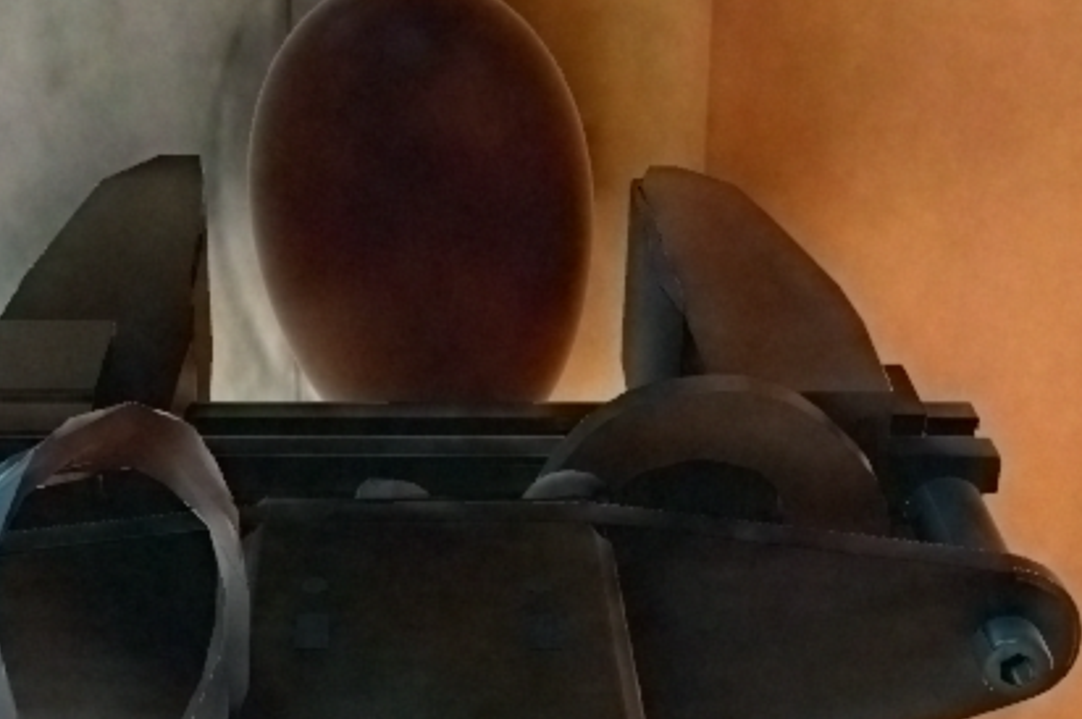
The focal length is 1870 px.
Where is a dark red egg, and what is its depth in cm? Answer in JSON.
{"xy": [403, 224], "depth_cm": 19.5}
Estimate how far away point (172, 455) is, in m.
0.12
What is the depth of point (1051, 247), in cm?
19.6
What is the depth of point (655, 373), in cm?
17.5
